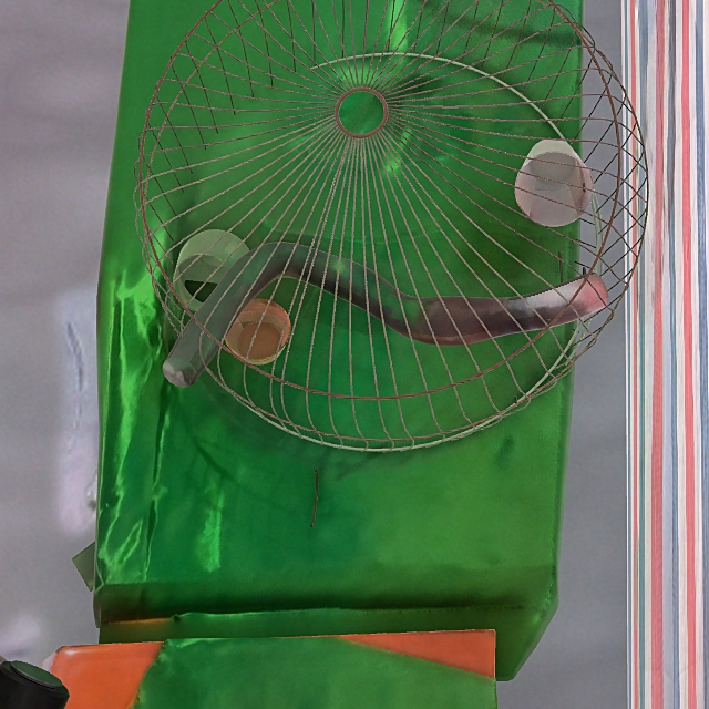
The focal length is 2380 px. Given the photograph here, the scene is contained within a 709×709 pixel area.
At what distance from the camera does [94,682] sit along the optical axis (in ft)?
7.71

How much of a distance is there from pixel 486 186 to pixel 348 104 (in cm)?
17.9

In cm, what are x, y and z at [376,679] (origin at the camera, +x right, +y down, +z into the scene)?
(2.1, 31.8, 233.2)

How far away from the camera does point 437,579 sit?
241.3cm

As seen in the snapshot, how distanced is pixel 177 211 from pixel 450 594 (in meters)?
0.51

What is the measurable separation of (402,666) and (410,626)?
0.240 ft

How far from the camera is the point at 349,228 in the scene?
2.54m

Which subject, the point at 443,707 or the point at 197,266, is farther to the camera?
the point at 197,266

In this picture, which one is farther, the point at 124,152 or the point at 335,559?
the point at 124,152

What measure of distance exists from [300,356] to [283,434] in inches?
3.45

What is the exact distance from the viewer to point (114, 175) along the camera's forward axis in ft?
8.48

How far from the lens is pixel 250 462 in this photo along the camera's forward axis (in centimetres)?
246.4

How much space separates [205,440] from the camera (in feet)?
8.12

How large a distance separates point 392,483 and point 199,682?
11.42 inches

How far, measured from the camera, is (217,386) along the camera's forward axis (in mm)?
2493

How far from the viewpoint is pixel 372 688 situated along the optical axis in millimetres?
2329

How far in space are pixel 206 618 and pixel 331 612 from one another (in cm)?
12.7

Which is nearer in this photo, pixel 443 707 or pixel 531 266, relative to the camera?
pixel 443 707

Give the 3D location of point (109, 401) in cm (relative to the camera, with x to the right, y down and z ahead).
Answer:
(-25.7, 4.9, 249.8)

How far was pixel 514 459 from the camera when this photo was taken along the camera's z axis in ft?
8.03

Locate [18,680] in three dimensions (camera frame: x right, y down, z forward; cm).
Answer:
(-26.8, 26.0, 190.1)
